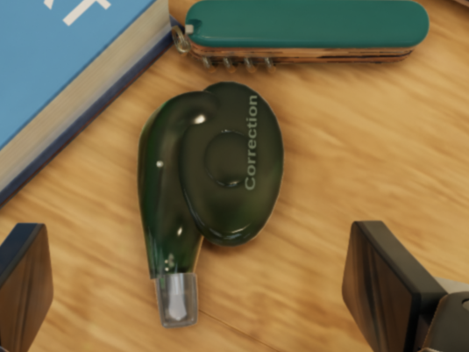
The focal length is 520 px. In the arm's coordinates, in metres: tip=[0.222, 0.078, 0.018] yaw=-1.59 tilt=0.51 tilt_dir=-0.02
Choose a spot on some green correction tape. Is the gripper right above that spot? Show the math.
Green correction tape: at (202, 175)
Going straight down, the gripper lands at: (195, 253)
Gap right in the picture ≈ 0.003 m
Gap up in the picture ≈ 0.026 m
Picture right, in the arm's axes = (cos(yaw), sin(yaw)) = (cos(-1.59), sin(-1.59)) = (-0.019, -1.000)
Picture up, in the arm's axes = (-sin(yaw), cos(yaw)) = (1.000, -0.019)
Move = gap right · picture right + gap up · picture up = 0.003 · (-0.019, -1.000) + 0.026 · (1.000, -0.019) = (0.026, -0.003) m
Goal = tip + move = (0.222, 0.078) + (0.026, -0.003) = (0.248, 0.075) m
Distance to move = √(0.026² + (-0.003)²) = 0.026 m
Lined up (within 0.02 m)? 0.026 ≥ 0.02, so no
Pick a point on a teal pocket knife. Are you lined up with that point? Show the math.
Teal pocket knife: at (312, 29)
Going straight down, the gripper lands at: (195, 253)
Gap right in the picture ≈ 0.041 m
Gap up in the picture ≈ 0.079 m
Picture right, in the arm's axes = (cos(yaw), sin(yaw)) = (cos(-1.59), sin(-1.59)) = (-0.019, -1.000)
Picture up, in the arm's axes = (-sin(yaw), cos(yaw)) = (1.000, -0.019)
Move = gap right · picture right + gap up · picture up = 0.041 · (-0.019, -1.000) + 0.079 · (1.000, -0.019) = (0.078, -0.043) m
Goal = tip + move = (0.222, 0.078) + (0.078, -0.043) = (0.300, 0.035) m
Distance to move = √(0.078² + (-0.043)²) = 0.089 m
Lined up (within 0.02 m)? 0.089 ≥ 0.02, so no
